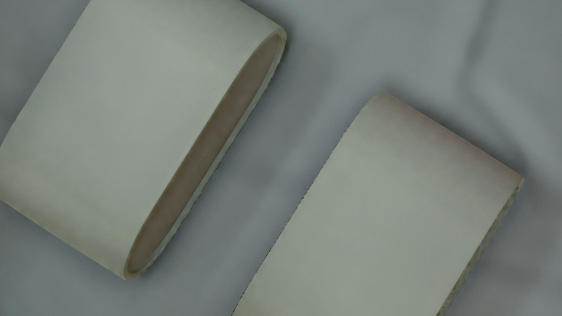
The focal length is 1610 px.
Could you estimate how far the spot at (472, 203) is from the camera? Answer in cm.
38.1
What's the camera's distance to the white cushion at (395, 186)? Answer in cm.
38.3
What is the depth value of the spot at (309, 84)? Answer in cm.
42.9
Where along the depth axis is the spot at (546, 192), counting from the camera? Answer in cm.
41.7
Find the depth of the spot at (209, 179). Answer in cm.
42.9
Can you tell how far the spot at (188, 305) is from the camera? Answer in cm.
42.6
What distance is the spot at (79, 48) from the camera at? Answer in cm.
39.8
